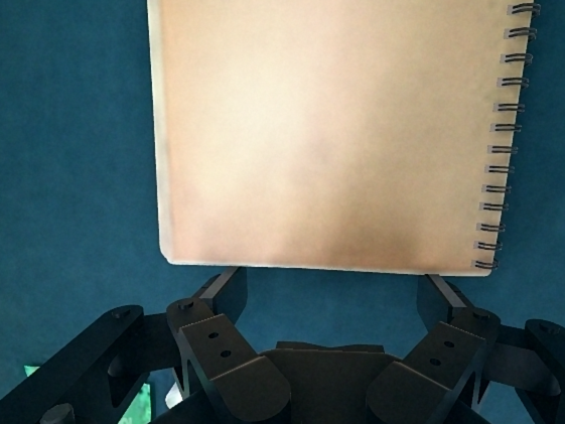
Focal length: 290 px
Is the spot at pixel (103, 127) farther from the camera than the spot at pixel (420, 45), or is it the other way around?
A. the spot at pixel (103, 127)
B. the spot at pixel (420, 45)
A. the spot at pixel (103, 127)
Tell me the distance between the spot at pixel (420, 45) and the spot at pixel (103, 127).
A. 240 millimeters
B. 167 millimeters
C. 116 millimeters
B. 167 millimeters
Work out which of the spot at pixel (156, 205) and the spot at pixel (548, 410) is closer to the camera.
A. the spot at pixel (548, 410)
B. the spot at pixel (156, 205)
A. the spot at pixel (548, 410)
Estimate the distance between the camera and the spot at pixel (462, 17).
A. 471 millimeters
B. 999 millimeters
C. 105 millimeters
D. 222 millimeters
C. 105 millimeters
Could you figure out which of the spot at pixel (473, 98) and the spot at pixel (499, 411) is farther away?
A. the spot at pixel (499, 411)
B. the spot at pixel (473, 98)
A. the spot at pixel (499, 411)
